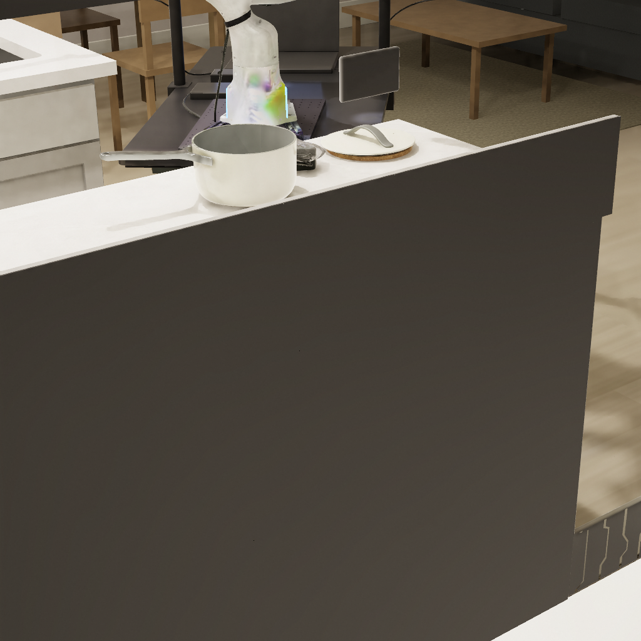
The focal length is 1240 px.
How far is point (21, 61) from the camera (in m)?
3.412
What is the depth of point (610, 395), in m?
3.591
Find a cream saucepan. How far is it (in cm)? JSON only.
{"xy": [233, 180], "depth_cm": 228.9}
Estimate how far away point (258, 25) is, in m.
2.867
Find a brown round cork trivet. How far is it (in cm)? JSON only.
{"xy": [406, 151], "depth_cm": 259.9}
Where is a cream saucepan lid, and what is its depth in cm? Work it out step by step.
Pixel: (365, 135)
Edges: (321, 140), (415, 140)
Size in pixels = 415 - 321 = 94 px
Actual size ≈ 20.2 cm
Depth = focal length * actual size / size in pixels = 1240 * 20.2 / 94 = 266.5 cm
